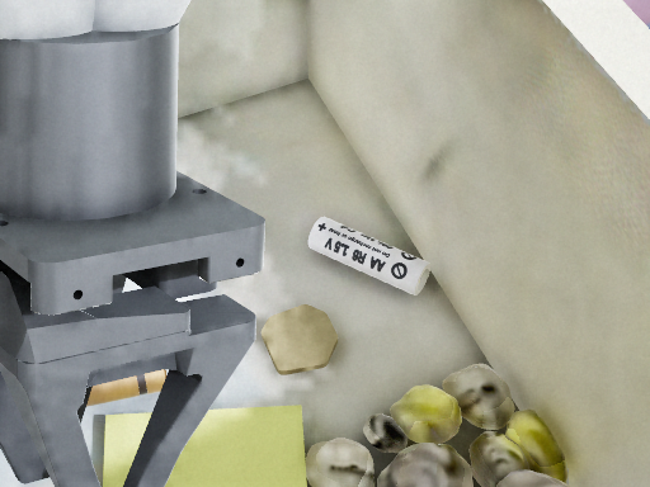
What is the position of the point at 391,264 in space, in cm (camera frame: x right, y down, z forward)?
(2.6, 0.8, 54.3)

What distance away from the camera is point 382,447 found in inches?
19.65

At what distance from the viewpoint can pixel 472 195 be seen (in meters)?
0.499

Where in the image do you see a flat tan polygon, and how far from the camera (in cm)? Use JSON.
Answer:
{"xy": [309, 341], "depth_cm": 53.1}

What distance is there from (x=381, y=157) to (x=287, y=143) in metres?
0.051

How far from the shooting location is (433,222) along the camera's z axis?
0.541 m

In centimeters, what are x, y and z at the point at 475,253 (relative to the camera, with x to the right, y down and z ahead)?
(5.5, 0.4, 51.2)

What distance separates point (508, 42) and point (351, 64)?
0.149m

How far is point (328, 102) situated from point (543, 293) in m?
0.183

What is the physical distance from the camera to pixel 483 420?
19.82 inches

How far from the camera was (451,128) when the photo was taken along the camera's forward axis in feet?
1.628

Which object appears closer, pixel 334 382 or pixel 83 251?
pixel 83 251

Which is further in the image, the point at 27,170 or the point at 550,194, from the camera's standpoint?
the point at 550,194

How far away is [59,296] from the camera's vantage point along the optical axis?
0.324 meters

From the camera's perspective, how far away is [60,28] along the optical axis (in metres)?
0.338

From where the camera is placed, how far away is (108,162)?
347 millimetres

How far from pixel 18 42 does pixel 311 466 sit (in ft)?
0.700

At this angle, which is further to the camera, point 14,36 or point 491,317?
point 491,317
